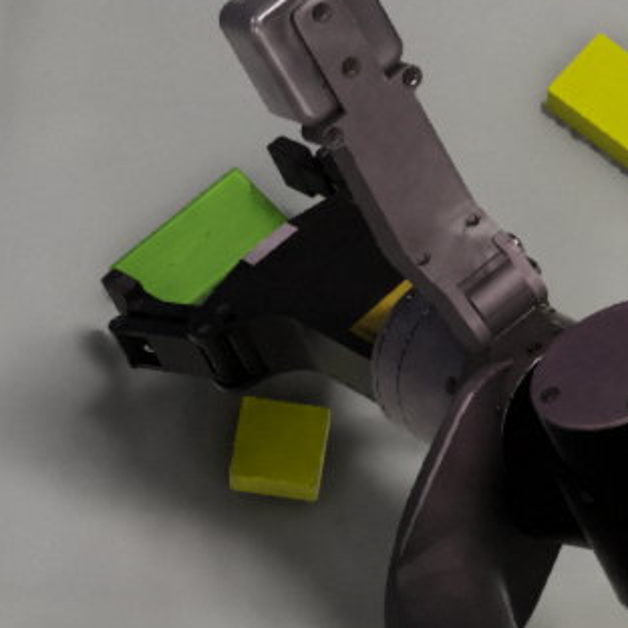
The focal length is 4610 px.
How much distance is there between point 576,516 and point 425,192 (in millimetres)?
111

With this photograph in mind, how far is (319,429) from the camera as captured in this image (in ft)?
5.230

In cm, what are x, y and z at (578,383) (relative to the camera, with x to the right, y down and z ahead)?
(7.8, 2.1, 136.8)

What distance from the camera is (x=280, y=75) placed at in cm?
138.4

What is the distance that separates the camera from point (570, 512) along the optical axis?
1395 millimetres

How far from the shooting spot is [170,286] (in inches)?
63.63

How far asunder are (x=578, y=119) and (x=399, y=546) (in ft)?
0.982

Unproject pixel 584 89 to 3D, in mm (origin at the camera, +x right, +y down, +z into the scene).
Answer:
(97, -80, 1649)

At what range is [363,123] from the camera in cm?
139.6

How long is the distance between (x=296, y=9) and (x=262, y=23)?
0.011m

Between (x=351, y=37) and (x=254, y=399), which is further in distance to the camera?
(x=254, y=399)

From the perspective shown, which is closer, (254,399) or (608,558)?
(608,558)

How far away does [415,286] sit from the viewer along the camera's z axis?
142.1 centimetres

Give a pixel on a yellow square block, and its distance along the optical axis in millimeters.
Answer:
[292, 467], 1588 millimeters

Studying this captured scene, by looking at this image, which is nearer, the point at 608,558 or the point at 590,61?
the point at 608,558

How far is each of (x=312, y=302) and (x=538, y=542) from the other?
0.131 m

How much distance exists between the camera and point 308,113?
1390mm

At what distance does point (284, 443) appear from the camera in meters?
1.592
